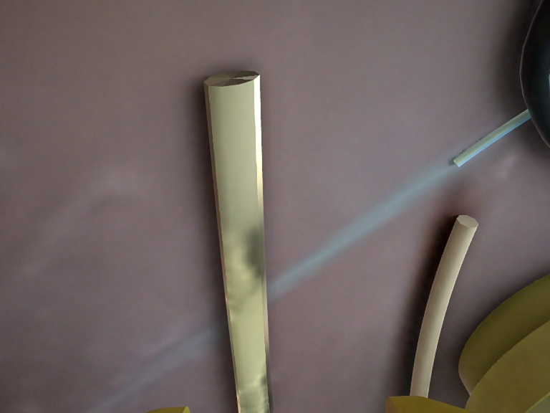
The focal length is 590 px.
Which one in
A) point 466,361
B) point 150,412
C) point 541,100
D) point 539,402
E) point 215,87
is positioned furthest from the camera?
point 466,361

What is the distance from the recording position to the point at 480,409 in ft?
0.667

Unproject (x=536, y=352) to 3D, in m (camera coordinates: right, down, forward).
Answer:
(0.083, 0.046, 0.188)

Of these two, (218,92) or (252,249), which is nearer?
(218,92)

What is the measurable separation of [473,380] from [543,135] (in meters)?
0.108

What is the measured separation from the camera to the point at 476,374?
21.8 cm

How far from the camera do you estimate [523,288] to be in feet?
0.685

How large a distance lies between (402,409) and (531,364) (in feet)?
0.400

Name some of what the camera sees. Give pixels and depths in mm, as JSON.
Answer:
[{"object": "beige cane", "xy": [424, 350], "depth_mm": 200}, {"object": "dried stalk", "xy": [253, 371], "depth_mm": 186}]

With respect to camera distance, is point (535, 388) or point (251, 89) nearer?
point (251, 89)

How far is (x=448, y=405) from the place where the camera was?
86mm

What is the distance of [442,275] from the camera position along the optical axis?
0.181 metres

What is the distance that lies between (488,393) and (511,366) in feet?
0.045

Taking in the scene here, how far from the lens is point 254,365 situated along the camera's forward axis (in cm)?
18.4

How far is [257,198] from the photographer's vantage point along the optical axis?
0.143 meters

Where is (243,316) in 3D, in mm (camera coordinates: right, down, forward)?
(-9, 31, 168)

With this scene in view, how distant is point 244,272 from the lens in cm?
15.7

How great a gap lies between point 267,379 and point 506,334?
85 millimetres
